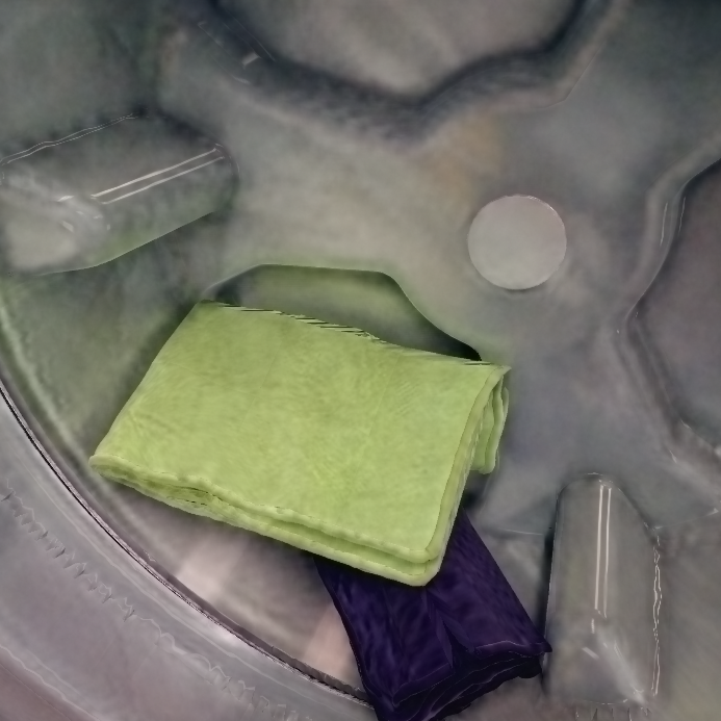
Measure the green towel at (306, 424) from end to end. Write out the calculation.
Real size ≈ 9.6 cm
Edge pixels: (146, 371), (467, 478)
Size in the image = √((467 - 146)² + (478 - 371)²) = 338 px
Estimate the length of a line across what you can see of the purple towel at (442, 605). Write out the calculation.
Real size ≈ 4.8 cm
Edge pixels: (351, 648), (505, 577)
Size in the image = √((505 - 351)² + (648 - 577)²) = 170 px
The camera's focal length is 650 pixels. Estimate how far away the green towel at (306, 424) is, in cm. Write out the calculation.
Distance = focal length × real size / size in the image = 650 × 9.6 / 338 = 18.5 cm
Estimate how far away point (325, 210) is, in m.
0.19
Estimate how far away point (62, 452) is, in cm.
17.6
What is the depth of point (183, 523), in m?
0.20
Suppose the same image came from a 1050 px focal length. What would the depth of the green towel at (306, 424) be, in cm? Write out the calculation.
Distance = focal length × real size / size in the image = 1050 × 9.6 / 338 = 29.8 cm
